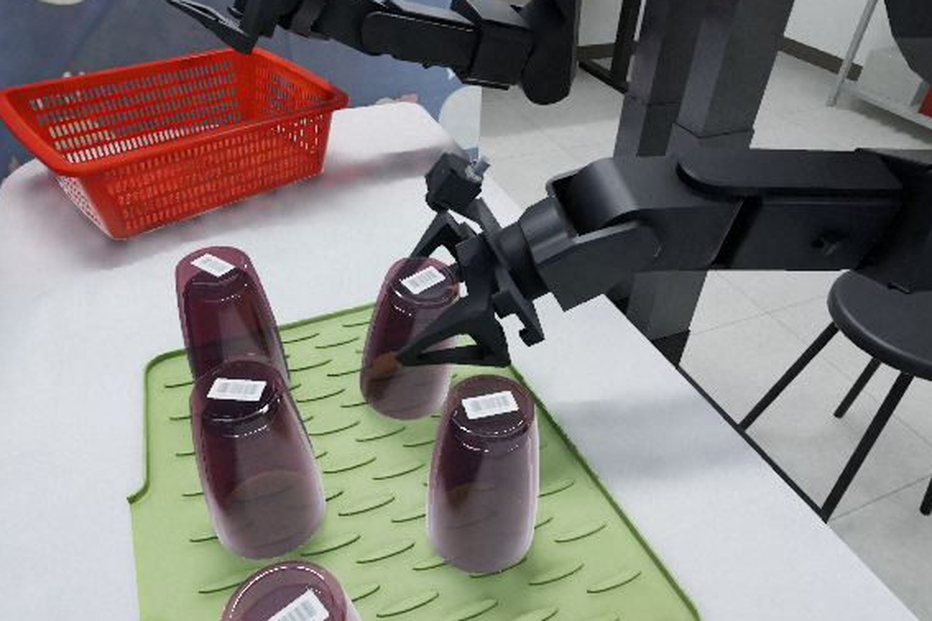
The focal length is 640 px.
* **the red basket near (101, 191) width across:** 318 mm
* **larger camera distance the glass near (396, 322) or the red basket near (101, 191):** the red basket
